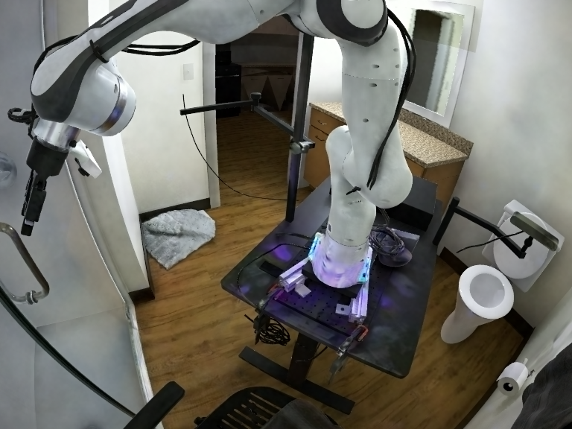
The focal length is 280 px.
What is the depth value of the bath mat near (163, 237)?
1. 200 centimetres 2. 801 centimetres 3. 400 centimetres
1. 200 centimetres
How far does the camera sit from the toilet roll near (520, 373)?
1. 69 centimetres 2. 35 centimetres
1. 69 centimetres
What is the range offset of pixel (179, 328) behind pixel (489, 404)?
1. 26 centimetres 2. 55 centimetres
2. 55 centimetres
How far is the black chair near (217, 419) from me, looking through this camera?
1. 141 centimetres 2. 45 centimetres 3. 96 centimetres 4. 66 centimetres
4. 66 centimetres
